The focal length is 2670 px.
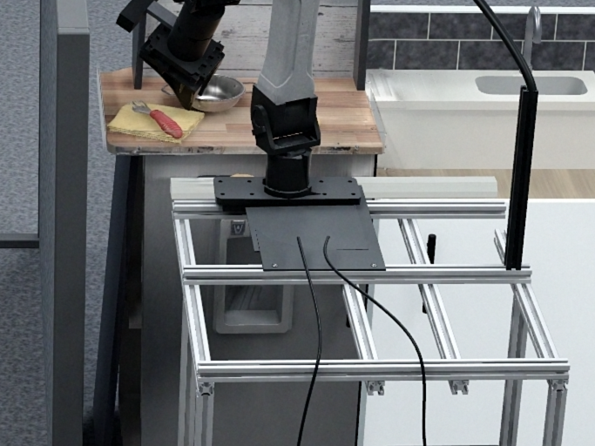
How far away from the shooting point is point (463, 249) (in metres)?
4.014

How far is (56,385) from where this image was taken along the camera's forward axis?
12.476 ft

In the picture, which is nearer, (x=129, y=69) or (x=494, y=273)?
(x=494, y=273)

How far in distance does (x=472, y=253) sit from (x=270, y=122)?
0.543m

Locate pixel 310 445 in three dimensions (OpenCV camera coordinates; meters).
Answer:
(0.020, 0.341, 4.092)

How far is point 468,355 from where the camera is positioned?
4097 mm

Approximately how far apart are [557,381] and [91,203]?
1.868m

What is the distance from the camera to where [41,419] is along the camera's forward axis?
4.290 m

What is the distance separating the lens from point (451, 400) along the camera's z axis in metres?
4.129

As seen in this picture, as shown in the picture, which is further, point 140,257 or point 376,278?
point 140,257

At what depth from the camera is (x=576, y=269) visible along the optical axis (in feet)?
13.285

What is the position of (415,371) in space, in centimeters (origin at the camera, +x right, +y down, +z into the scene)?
(14.6, 18.3, 327.9)

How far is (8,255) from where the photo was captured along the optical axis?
4.802 m

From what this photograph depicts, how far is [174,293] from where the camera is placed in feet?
12.959

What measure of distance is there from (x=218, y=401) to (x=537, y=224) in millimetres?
552

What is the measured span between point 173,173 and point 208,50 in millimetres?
185
